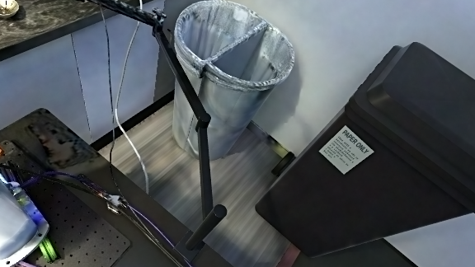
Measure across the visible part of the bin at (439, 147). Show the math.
True size ≈ 52.8 cm
Opposite edges: (335, 115), (453, 218)
Apparent size = √((453 − 335)² + (218 − 115)²) = 157 px
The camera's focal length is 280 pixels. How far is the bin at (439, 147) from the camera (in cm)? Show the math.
Distance from the camera = focal length × true size / apparent size = 280 × 52.8 / 157 = 94.2 cm
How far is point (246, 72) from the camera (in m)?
1.674
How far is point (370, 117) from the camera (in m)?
0.916
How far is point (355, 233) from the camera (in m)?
1.323
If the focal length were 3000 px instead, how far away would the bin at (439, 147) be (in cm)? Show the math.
Distance from the camera = focal length × true size / apparent size = 3000 × 52.8 / 157 = 1008.9 cm
